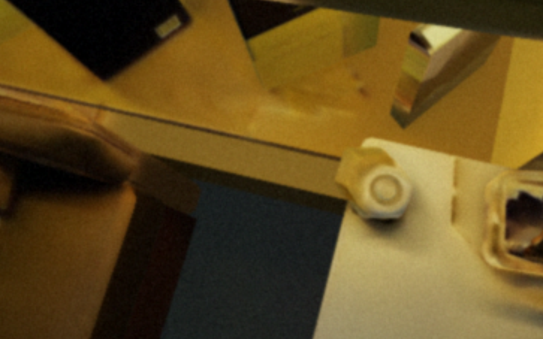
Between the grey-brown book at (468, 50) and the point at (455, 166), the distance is 13.1 cm.
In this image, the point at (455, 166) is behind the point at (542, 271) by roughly 6.7 cm.
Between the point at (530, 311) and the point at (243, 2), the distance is 41.9 cm.
